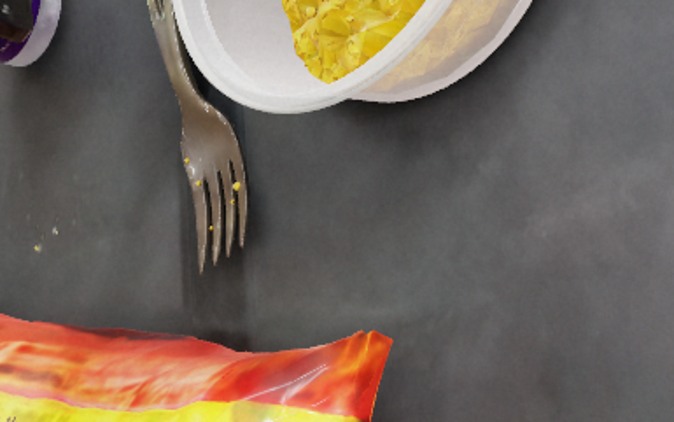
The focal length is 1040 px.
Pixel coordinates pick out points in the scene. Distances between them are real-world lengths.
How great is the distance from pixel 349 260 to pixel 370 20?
0.066 meters

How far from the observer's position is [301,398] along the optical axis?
0.234m

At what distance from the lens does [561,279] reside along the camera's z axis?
242mm

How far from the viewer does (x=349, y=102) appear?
29.7 cm

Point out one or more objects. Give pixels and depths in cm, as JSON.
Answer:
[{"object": "fork", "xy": [202, 130], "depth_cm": 33.6}, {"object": "clear plastic bowl", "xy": [450, 34], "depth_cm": 24.4}]

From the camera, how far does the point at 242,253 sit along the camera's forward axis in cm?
32.1

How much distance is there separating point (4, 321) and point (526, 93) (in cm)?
22.3

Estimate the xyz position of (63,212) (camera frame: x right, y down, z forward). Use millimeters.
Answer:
(-104, 1, 396)

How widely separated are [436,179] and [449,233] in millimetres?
15

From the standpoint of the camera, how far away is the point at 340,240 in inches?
11.52

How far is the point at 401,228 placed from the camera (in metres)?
0.277

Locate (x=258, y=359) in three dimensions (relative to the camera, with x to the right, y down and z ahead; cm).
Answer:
(-1.9, 3.6, 25.4)

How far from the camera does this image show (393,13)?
0.276 meters

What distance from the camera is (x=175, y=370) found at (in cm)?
28.4

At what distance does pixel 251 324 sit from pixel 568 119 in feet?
0.392
